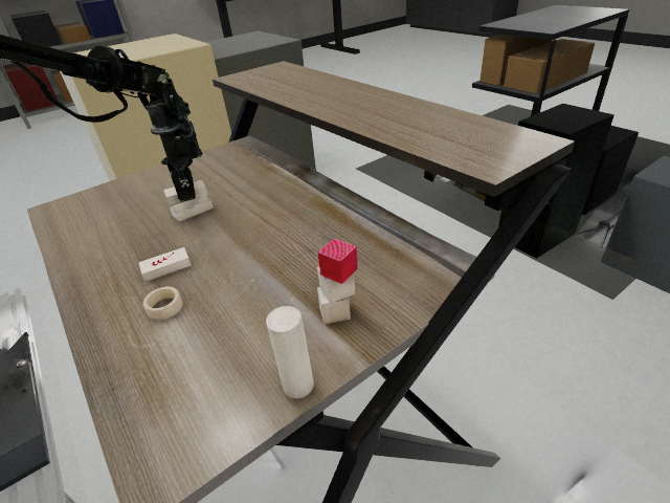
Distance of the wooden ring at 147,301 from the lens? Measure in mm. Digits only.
490
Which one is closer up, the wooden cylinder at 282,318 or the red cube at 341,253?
wooden cylinder
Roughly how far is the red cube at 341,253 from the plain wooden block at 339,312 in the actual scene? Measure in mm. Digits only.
77
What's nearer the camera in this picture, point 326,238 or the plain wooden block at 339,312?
plain wooden block at 339,312
